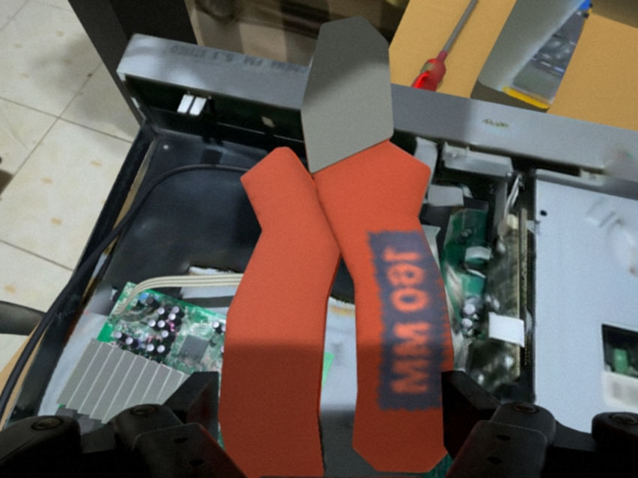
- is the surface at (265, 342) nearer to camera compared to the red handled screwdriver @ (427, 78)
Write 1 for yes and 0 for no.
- 1
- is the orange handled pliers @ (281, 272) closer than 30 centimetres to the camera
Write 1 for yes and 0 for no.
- 1
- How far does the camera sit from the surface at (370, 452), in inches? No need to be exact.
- 5 inches.
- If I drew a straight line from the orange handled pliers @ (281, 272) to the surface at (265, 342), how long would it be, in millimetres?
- 22 millimetres.
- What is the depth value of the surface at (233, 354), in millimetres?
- 140 millimetres.
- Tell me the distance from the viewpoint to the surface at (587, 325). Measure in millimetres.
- 244 millimetres.
